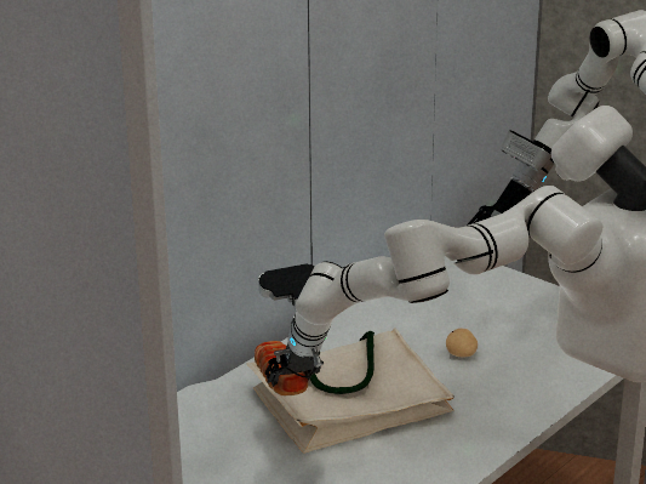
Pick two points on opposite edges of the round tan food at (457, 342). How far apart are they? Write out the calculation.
Physical span ≈ 6.0 cm
Endpoints: (446, 342), (477, 342)
Span in the image = 477 - 446 = 31 px
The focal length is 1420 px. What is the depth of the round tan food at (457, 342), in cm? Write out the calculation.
Depth = focal length * physical span / span in the image = 1420 * 6.0 / 31 = 274.8 cm
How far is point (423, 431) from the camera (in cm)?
257.6
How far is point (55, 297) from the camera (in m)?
2.079
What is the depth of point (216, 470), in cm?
248.9
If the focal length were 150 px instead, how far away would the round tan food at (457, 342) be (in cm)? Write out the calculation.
Depth = focal length * physical span / span in the image = 150 * 6.0 / 31 = 29.0 cm
